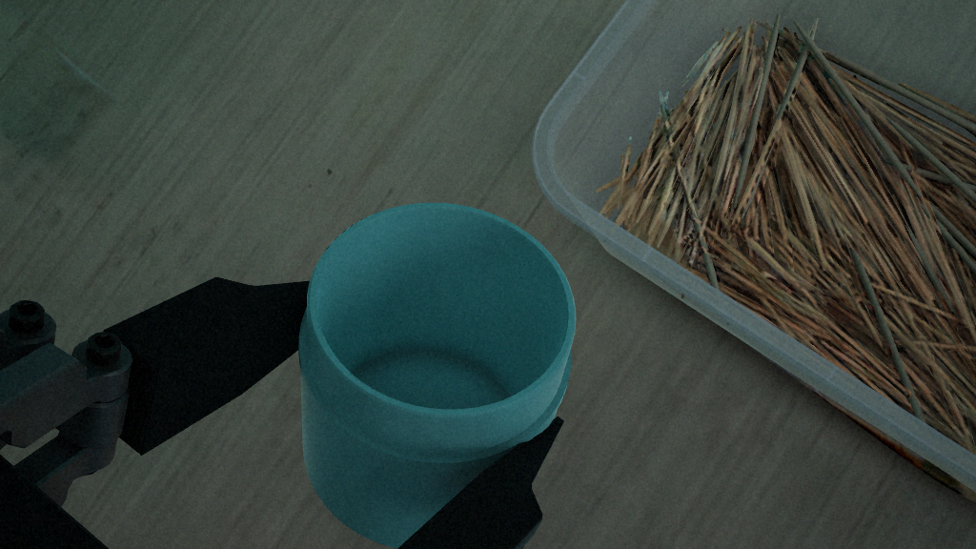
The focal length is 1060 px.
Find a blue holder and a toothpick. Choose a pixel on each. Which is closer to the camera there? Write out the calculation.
Blue holder: at (418, 408), depth ≈ 17.6 cm
Toothpick: at (903, 173), depth ≈ 30.3 cm
Depths: 17.6 < 30.3
Answer: blue holder
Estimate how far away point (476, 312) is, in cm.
22.9
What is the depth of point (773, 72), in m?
0.315
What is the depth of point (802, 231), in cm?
30.4
